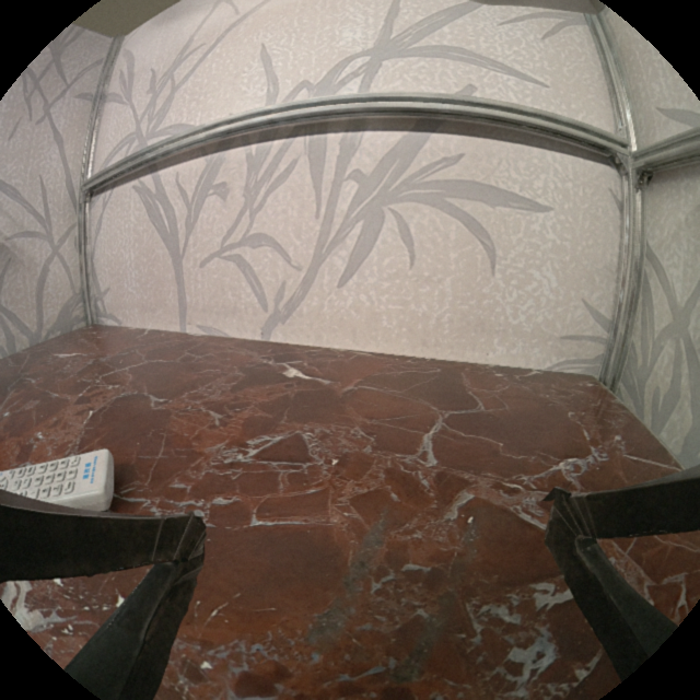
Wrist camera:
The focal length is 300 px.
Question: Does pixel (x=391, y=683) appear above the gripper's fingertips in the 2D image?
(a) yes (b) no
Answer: b

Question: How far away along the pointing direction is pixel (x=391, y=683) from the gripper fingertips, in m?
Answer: 0.012 m

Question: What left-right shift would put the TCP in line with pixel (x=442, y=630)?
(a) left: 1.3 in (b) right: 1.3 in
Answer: b

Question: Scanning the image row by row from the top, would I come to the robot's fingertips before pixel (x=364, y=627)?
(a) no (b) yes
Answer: b

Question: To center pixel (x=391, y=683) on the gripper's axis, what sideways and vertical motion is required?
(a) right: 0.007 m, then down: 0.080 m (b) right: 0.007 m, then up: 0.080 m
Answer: a

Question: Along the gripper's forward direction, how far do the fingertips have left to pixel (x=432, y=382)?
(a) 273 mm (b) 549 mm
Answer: a

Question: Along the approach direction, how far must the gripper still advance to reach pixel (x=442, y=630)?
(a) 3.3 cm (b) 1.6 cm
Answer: a

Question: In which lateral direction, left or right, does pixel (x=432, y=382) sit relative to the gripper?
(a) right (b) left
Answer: a

